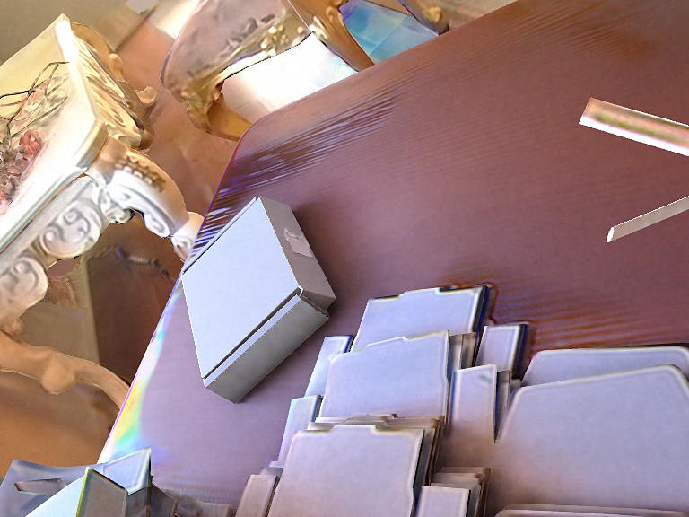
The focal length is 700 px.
depth of the paper strip at pixel column 674, row 132
Approx. 15.8 cm
Camera distance of the cardboard box at pixel column 263, row 312?
Approx. 41.2 cm
Is the flowers at pixel column 13, row 180 nearer to the camera than pixel column 540, row 78, or the other way round?
Pixel column 540, row 78
Report the depth value at the box blank at pixel column 466, row 348.
Approx. 32.7 cm
Could you estimate how far pixel column 621, row 119 is from the camera?
Approx. 16.1 cm
Which object, pixel column 597, row 444 or pixel column 305, row 398, has more distance to the camera?
Pixel column 305, row 398
Could you estimate how far pixel column 161, row 395 is from the camera?
Approx. 48.9 cm
Need depth of pixel column 598, row 13 from the camera.
Approx. 41.1 cm
